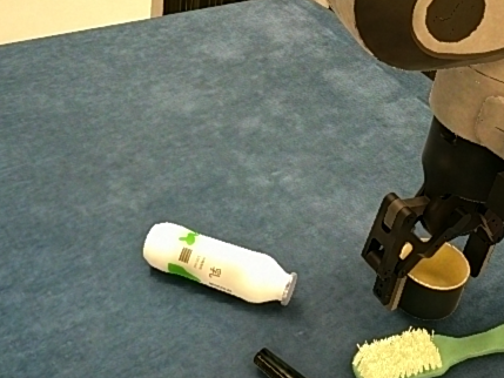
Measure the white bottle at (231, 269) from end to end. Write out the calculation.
Physical span ~ 11.4 cm
Edges: (145, 240), (284, 287)
Span in pixels = sqrt((284 - 145)**2 + (287 - 240)**2) = 147 px
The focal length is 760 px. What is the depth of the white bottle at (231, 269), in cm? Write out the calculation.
Distance = focal length * physical span / span in pixels = 760 * 11.4 / 147 = 58.9 cm
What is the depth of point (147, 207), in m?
0.661
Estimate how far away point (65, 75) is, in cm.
79.2
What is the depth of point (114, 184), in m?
0.676
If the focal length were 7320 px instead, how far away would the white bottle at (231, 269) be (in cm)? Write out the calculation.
Distance = focal length * physical span / span in pixels = 7320 * 11.4 / 147 = 567.7 cm
